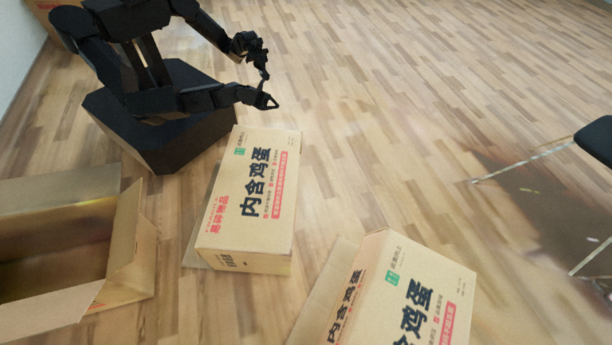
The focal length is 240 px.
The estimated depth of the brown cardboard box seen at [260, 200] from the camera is 96.4 cm.
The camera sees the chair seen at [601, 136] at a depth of 111.6 cm.
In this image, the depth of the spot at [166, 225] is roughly 119.0 cm.
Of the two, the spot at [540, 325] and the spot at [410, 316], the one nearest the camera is the spot at [410, 316].
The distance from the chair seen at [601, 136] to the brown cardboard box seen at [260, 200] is 156.6 cm.
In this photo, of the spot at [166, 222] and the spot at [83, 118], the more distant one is the spot at [83, 118].
